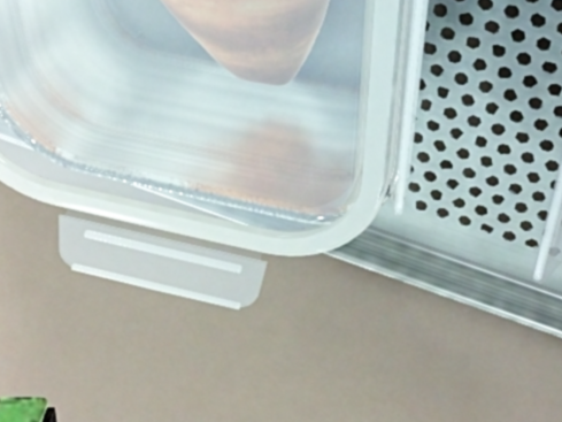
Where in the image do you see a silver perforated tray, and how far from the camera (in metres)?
(452, 263), 0.368 metres

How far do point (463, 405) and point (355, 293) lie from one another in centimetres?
7.0

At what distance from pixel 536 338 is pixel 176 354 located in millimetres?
167

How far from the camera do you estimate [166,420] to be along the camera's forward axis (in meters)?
0.51

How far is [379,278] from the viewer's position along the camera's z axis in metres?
0.39

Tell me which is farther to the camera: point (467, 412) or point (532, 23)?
point (467, 412)

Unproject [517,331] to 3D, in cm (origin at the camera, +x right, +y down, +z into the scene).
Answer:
(9.0, 4.6, 38.5)

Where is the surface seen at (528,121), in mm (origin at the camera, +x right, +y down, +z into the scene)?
(78, -28, 321)

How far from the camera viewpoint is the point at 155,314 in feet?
1.49

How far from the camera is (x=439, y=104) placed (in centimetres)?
32.8

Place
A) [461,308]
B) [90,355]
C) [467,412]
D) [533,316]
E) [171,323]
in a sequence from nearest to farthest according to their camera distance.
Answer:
[533,316]
[461,308]
[467,412]
[171,323]
[90,355]

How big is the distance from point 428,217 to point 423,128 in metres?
0.04

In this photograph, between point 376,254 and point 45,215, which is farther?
point 45,215

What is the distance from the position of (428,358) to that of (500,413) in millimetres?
40

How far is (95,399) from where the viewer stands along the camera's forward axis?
514 millimetres

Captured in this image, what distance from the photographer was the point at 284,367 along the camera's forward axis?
1.466ft

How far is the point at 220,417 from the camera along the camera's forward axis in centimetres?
48.8

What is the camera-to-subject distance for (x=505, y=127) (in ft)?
1.07
